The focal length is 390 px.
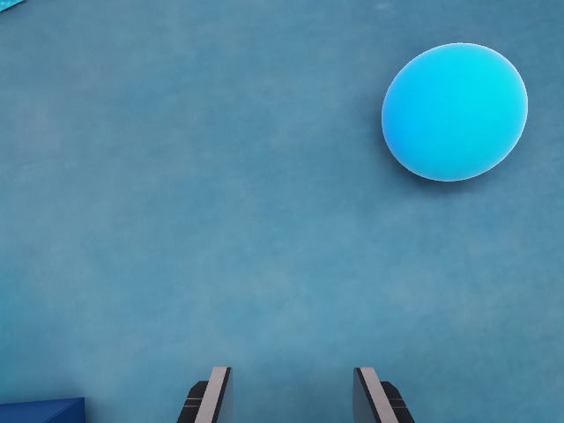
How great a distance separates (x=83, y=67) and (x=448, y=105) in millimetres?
188

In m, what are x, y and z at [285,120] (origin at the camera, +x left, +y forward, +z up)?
(-0.002, 0.214, 0.050)

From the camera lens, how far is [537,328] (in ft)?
0.675

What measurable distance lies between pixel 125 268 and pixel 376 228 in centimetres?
13.4

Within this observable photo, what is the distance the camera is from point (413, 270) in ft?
0.681

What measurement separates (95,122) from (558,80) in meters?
0.255

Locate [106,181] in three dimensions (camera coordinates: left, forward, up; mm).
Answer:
(94, 210, 16)

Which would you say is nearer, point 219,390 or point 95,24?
point 219,390

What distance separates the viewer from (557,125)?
0.216 metres

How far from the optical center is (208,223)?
20.9 centimetres

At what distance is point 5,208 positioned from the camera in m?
0.208

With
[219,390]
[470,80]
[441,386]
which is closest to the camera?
[219,390]

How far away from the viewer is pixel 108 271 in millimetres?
206

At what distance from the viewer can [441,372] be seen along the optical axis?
20.3 cm

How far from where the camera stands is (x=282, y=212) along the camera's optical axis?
0.210m

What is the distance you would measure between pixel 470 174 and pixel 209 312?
0.142 meters

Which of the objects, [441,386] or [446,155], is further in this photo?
[441,386]
